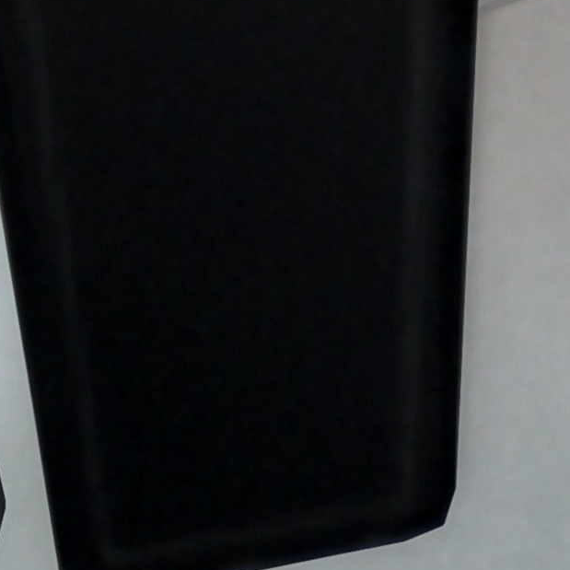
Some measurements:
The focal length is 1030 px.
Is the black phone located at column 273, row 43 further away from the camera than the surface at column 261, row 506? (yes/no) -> no
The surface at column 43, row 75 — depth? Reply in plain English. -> The z-distance from the camera to the surface at column 43, row 75 is 0.135 meters.
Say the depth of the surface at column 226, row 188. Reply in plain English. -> The z-distance from the camera to the surface at column 226, row 188 is 0.141 meters.
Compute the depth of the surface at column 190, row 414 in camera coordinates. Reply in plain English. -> The camera is separated from the surface at column 190, row 414 by 0.154 meters.
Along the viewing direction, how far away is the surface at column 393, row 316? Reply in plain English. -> Measured from the camera, the surface at column 393, row 316 is 0.148 meters away.
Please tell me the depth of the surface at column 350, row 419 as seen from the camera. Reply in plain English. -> From the lens, the surface at column 350, row 419 is about 0.155 meters away.
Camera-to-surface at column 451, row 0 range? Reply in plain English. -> The distance from the camera to the surface at column 451, row 0 is 0.131 meters.
